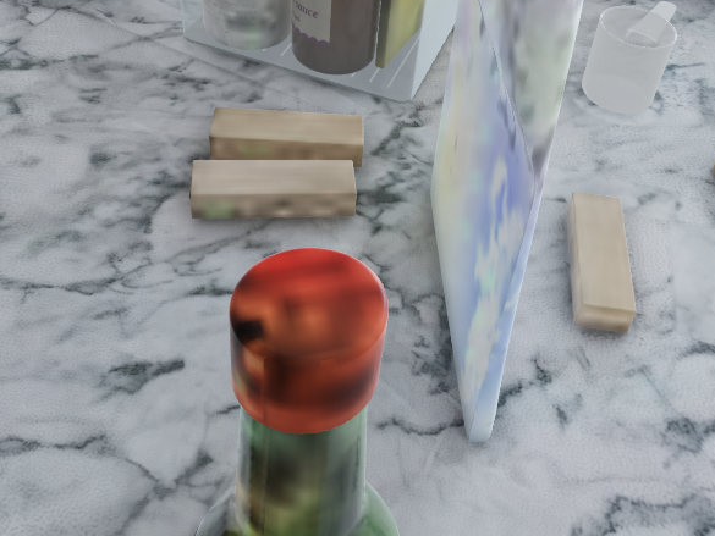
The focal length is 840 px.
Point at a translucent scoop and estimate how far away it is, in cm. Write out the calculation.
Pixel: (614, 78)
Opposite edges: (614, 112), (643, 8)
Span in the image = sqrt((643 - 614)**2 + (112 - 8)**2) = 108 px
Actual span ~ 6.6 cm
Depth = focal length * actual span / span in the image = 840 * 6.6 / 108 = 51.3 cm
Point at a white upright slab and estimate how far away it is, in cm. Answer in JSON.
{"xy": [491, 183], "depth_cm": 29.1}
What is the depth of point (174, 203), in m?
0.396
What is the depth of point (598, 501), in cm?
31.6
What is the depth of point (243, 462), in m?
0.151
